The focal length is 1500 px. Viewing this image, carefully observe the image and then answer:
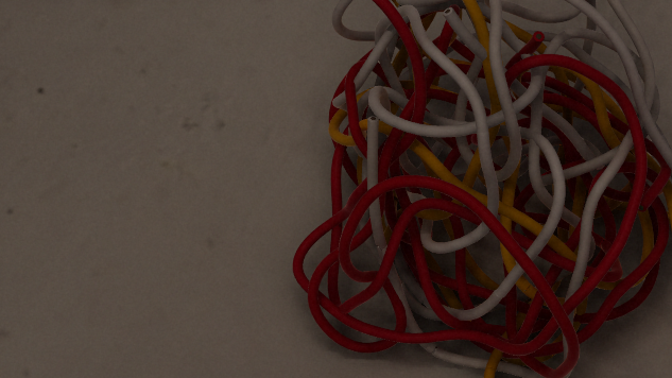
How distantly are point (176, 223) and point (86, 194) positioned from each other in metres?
0.024

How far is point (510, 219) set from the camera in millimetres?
303

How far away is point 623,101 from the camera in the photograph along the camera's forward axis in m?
0.300

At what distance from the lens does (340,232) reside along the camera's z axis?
1.094 feet

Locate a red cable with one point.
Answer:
(410,182)

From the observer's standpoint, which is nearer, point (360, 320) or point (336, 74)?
point (360, 320)

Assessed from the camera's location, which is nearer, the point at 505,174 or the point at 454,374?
the point at 505,174

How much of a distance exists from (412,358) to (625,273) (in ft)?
0.175

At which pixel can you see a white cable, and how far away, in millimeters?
(498, 6), 285 millimeters

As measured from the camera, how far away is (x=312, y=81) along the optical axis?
1.244 feet

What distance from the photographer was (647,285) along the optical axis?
329 millimetres

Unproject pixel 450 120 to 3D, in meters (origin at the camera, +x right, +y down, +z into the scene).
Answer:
(0.024, -0.014, 0.309)

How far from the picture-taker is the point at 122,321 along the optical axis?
13.45 inches

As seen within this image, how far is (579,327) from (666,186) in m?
0.038

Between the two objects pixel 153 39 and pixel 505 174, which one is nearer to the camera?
pixel 505 174

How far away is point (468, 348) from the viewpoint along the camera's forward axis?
0.334 metres

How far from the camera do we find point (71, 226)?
357 millimetres

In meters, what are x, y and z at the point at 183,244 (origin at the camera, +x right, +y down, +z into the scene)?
(-0.036, 0.013, 0.353)

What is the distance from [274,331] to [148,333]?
2.9cm
